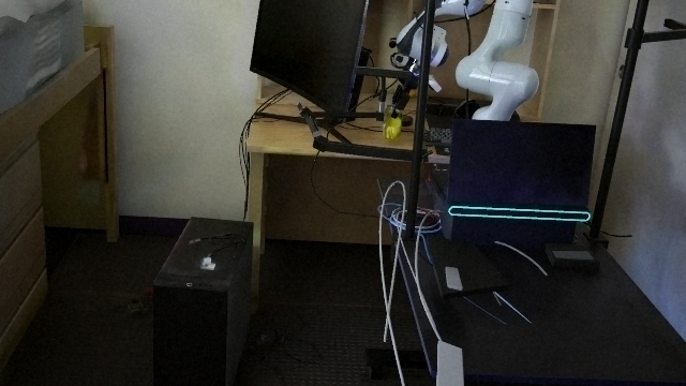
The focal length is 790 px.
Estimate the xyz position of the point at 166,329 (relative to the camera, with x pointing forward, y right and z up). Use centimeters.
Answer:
(245.7, -54.6, -42.3)

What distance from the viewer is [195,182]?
12.229 ft

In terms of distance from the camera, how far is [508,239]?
2159mm

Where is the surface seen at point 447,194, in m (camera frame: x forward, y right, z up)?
(2.106, 0.278, -0.004)

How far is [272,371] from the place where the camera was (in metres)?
2.831

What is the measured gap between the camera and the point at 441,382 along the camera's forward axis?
1.525 meters

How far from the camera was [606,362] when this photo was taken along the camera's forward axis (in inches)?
65.43

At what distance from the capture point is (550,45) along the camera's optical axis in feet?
10.754

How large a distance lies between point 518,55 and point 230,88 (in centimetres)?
130.4

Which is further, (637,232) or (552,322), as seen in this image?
(637,232)

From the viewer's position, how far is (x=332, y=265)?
3661 millimetres

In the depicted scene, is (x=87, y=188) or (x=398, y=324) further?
(x=87, y=188)

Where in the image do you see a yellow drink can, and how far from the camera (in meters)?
[389, 130], 2.869 meters

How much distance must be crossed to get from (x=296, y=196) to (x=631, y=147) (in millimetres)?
1468

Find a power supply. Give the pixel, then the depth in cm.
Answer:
(569, 254), 210.8 cm

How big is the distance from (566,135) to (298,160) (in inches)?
65.85

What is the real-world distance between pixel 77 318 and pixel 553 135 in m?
1.955

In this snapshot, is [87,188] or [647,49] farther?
[87,188]

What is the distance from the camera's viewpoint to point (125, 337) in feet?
9.732
